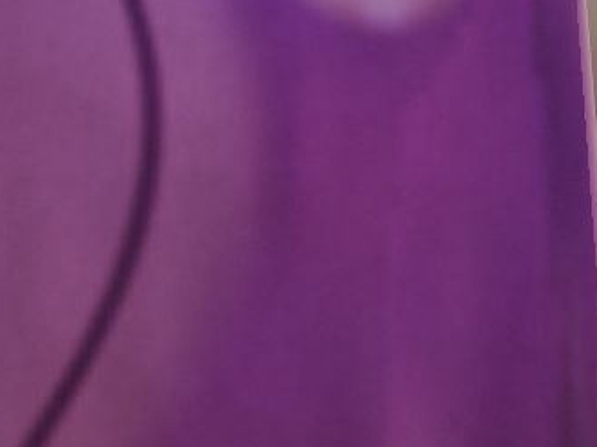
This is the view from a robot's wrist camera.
Question: Please tell me the depth of the spot at pixel (44, 390) as seen from the camera. Measure in centimetres. No need to be exact. Return JSON.
Answer: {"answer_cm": 9}

Question: How far back from the lens is the spot at pixel (587, 406) in centimetres? No need to be exact. Return JSON.
Answer: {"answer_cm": 9}

Question: Compute the depth of the spot at pixel (45, 158) in camera coordinates. Measure in centimetres. No need to be exact. Return JSON.
Answer: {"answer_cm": 9}

Question: From the camera, how far is the spot at pixel (227, 358) in centimetres? No need to be exact. Return JSON.
Answer: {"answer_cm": 9}

